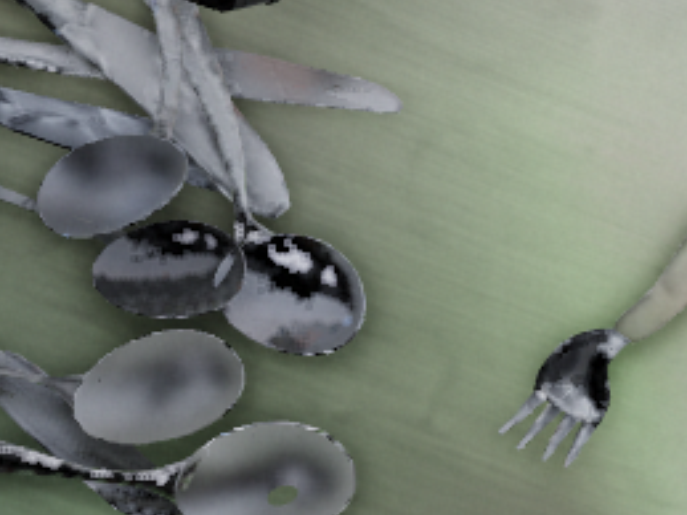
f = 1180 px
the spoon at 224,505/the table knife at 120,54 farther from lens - The table knife.
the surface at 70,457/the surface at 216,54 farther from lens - The surface at 216,54.
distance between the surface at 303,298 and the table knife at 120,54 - 11.2 centimeters.
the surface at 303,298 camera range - 40.9 centimeters.
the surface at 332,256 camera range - 40.9 centimeters.
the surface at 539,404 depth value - 39.9 centimeters.
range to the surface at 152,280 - 40.3 centimeters.
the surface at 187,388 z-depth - 38.8 centimeters.
